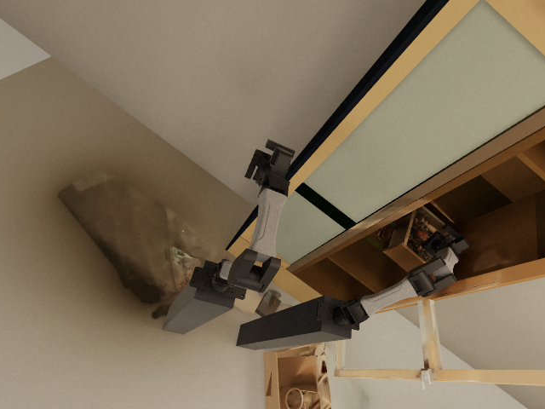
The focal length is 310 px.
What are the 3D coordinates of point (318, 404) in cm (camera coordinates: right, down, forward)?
(31.3, 133.8, 204.8)

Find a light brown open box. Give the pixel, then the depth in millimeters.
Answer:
(305, 364), 2116 millimeters

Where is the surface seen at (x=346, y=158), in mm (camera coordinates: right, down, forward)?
(295, -184, 1214)

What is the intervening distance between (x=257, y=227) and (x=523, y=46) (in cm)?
78.3

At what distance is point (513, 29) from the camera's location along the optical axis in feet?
2.302

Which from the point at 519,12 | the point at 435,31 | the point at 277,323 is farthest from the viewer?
the point at 277,323

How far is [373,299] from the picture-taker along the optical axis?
1.093m

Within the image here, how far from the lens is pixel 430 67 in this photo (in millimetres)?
845

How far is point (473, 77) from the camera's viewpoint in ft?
2.653

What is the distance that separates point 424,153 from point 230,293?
0.834 m

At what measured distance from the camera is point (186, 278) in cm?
213.5

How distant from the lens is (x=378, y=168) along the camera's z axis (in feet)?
3.846

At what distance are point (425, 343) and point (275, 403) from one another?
1048 millimetres

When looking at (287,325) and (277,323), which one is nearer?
(287,325)

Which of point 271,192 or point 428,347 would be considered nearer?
point 271,192

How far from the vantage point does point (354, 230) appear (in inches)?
58.48

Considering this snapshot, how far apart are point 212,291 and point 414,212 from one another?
3.398 feet

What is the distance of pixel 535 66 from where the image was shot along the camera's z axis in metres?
0.728
